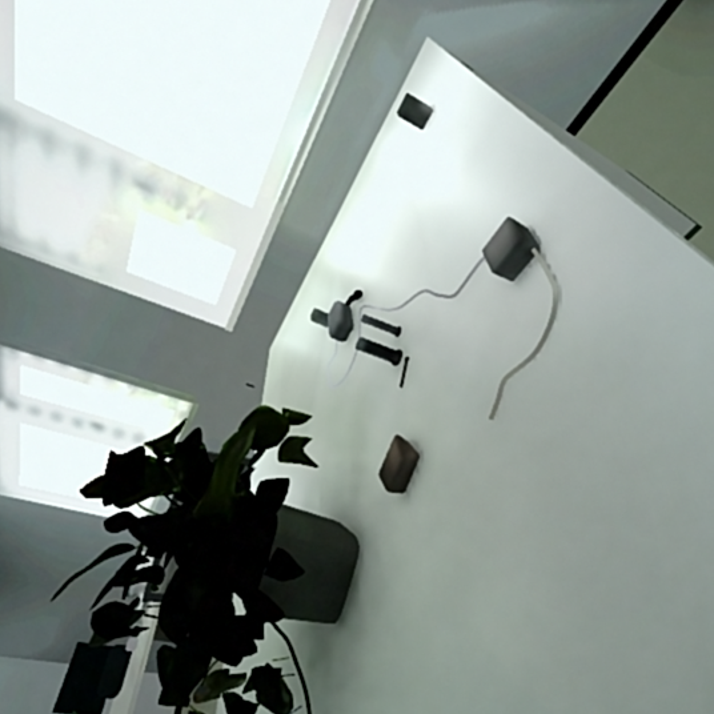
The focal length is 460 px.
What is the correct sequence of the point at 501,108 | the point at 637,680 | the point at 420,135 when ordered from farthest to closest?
the point at 420,135 > the point at 501,108 > the point at 637,680

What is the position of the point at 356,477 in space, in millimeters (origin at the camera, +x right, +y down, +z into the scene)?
(-1, 192, 724)

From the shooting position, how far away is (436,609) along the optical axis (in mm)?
448

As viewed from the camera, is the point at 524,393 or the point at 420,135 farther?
the point at 420,135

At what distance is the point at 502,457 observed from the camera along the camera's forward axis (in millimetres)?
442

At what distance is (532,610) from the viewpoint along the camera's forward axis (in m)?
0.351

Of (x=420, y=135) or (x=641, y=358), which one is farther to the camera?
(x=420, y=135)

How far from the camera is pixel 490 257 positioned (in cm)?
53.2

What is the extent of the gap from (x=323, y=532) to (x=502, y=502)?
28.4 centimetres

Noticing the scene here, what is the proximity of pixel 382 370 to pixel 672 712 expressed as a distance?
1.870ft

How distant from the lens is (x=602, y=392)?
0.368 m

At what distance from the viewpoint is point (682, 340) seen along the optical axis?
0.325m

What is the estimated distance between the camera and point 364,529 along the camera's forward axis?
0.640 m

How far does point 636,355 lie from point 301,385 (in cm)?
95.6

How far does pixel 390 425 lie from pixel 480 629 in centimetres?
32.4

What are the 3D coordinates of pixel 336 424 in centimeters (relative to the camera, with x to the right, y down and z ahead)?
(-4.0, 13.2, 89.1)

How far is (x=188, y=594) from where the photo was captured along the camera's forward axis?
0.465 meters
